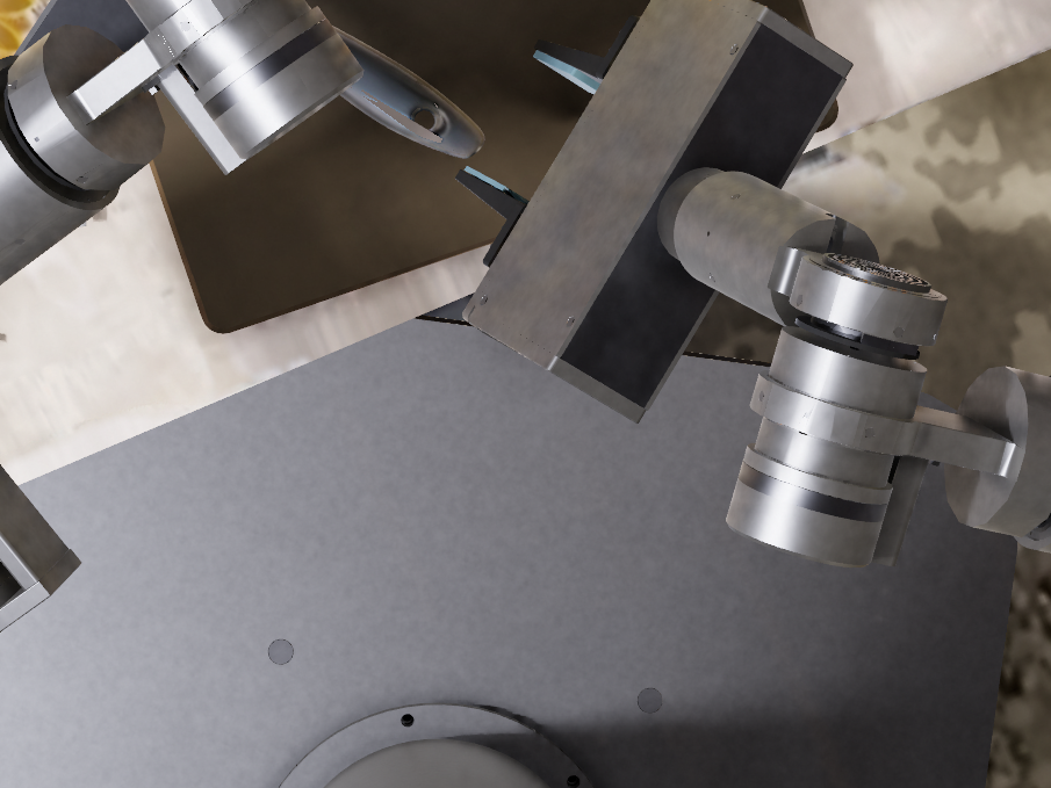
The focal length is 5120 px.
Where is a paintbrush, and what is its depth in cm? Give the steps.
Position in the image: (391, 93)
Edges: (382, 125), (414, 74)
Span in the image = √((414 - 382)² + (125 - 74)²) = 60 px
Real span ≈ 2.4 cm
Distance from the camera = focal length × real span / span in the image = 5120 × 2.4 / 60 = 204.8 cm
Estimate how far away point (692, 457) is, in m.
2.589
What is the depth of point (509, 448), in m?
2.582
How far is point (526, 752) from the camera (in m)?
2.568
